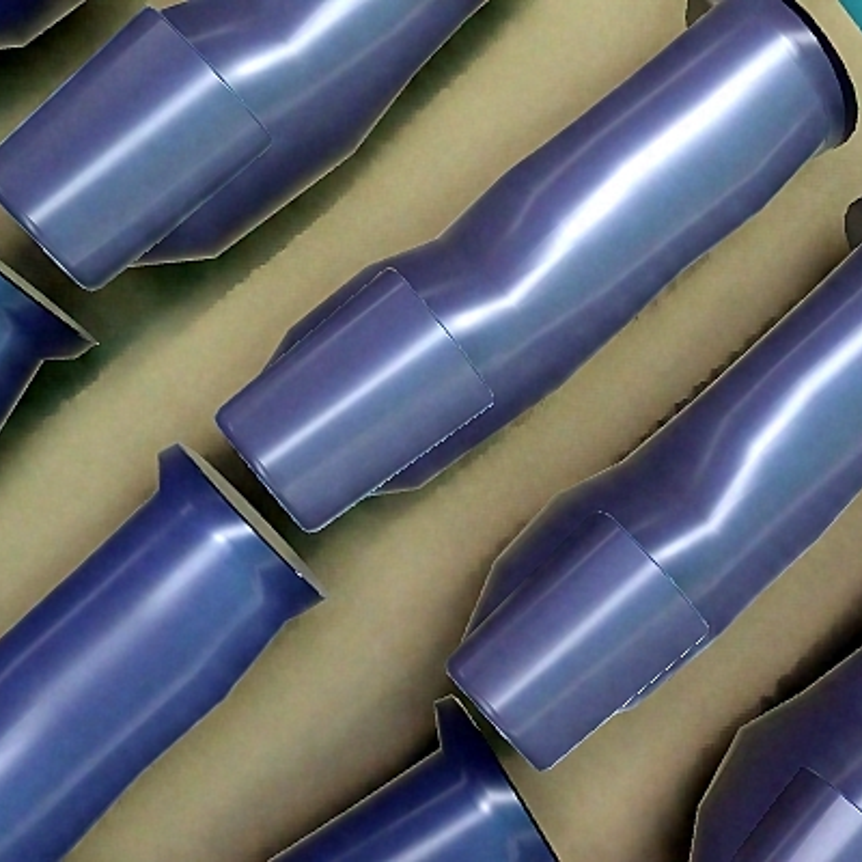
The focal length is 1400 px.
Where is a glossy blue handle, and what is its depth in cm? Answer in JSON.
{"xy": [98, 725], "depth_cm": 16.9}
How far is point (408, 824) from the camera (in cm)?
17.8
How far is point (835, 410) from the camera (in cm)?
18.5
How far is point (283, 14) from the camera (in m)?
0.167
